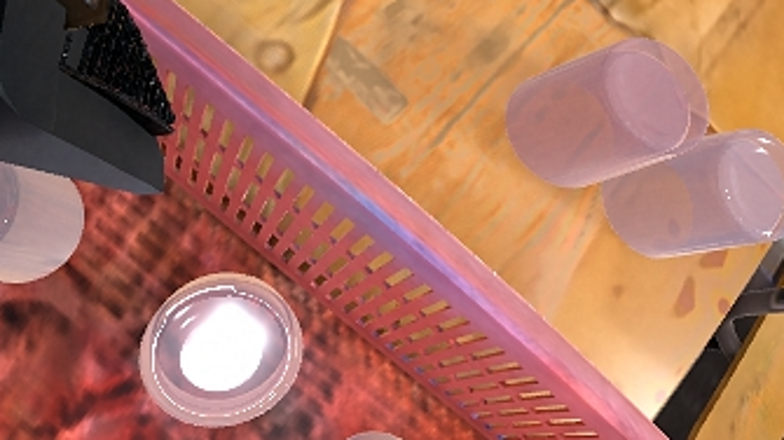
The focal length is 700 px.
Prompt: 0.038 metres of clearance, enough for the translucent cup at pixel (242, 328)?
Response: No

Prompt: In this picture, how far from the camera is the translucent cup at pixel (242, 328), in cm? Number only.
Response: 22.2

